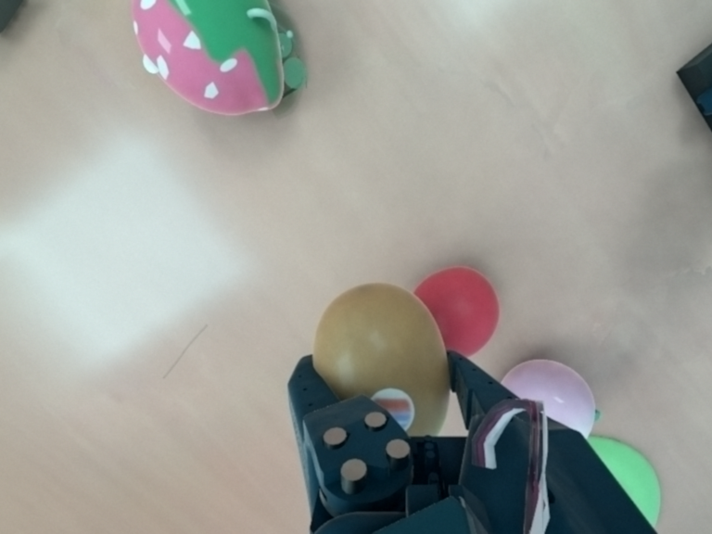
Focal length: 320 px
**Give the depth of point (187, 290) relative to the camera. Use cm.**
24.1 centimeters

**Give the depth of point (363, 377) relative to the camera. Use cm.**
11.1 centimeters

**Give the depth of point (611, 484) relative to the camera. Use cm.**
6.2 centimeters

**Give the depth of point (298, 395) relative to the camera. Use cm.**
11.2 centimeters

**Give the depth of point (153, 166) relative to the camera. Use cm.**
21.8 centimeters

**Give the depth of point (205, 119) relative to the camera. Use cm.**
20.3 centimeters

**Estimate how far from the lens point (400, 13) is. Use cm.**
16.8 centimeters

